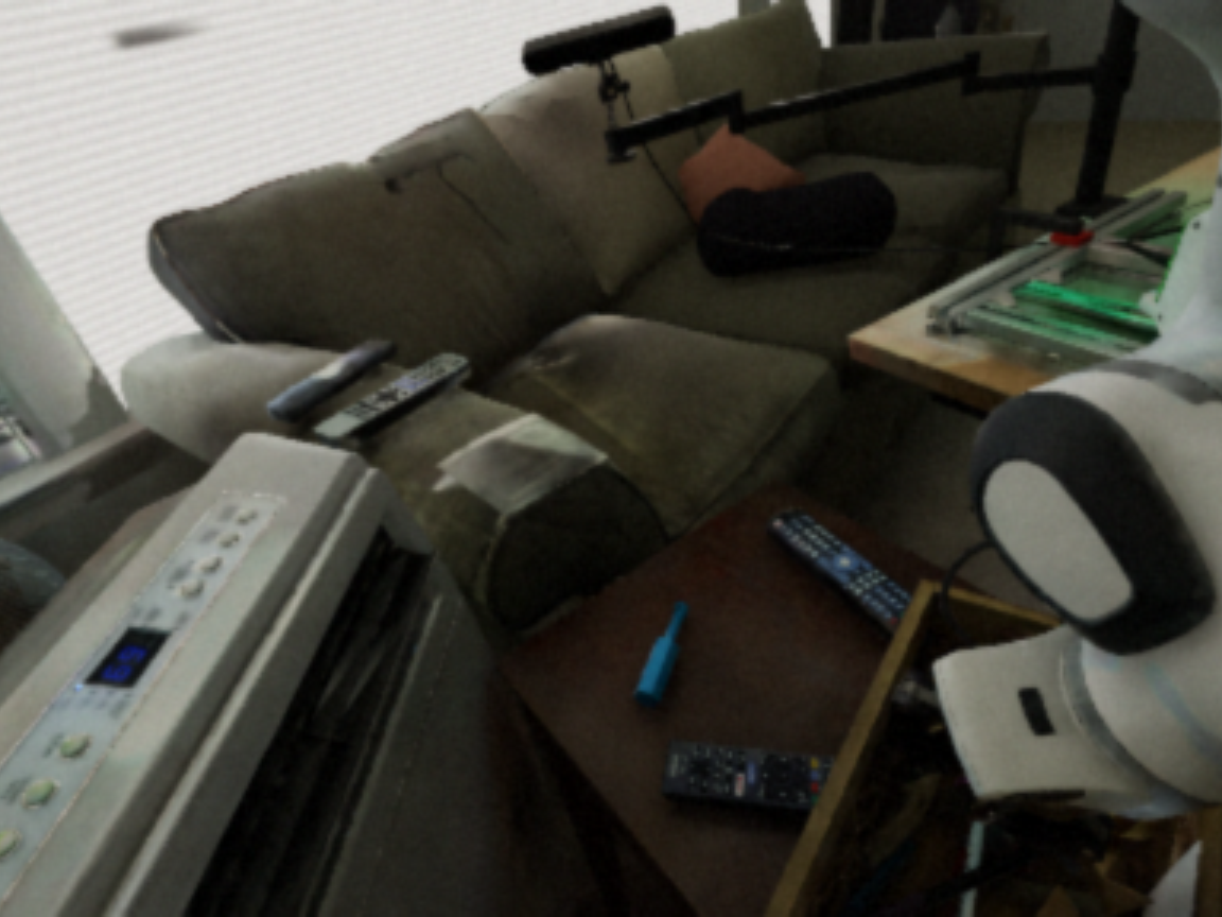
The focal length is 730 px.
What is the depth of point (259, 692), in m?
0.425
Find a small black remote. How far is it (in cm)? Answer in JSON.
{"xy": [698, 762], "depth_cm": 56.3}
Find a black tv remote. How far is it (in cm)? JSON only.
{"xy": [844, 565], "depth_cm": 69.2}
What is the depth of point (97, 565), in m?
0.569
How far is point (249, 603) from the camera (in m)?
0.464
